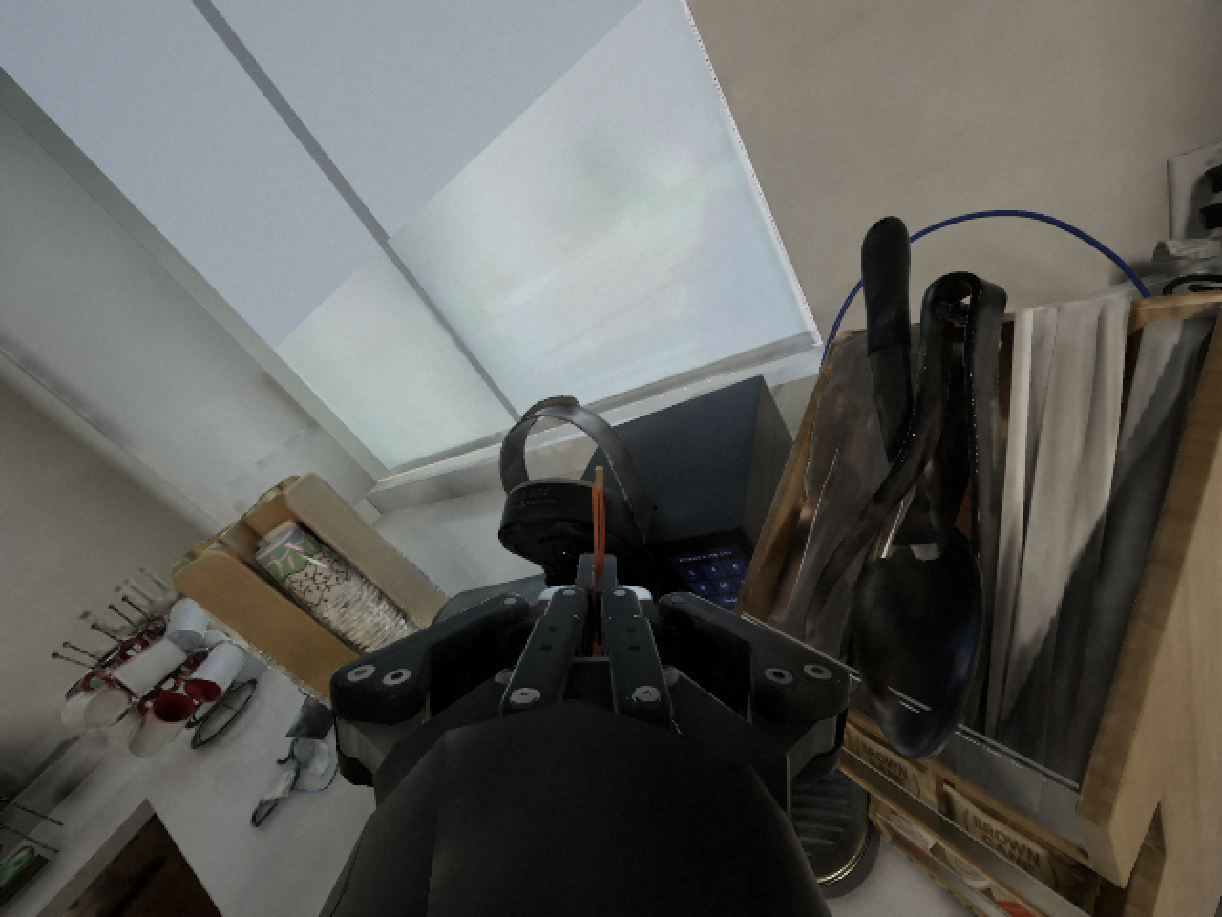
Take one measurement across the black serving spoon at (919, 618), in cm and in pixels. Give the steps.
Actual span ≈ 12.9 cm
Opposite edges: (919, 477), (919, 759)
Span in pixels = 759 - 477 = 282 px
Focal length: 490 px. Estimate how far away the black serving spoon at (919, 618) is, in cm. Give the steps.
Distance from the camera = focal length · actual span / span in pixels = 490 · 12.9 / 282 = 22.4 cm
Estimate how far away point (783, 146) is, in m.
0.702
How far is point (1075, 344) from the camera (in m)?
0.210
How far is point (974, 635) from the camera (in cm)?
20.2
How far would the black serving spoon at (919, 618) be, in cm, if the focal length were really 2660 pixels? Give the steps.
Distance from the camera = focal length · actual span / span in pixels = 2660 · 12.9 / 282 = 121.7 cm
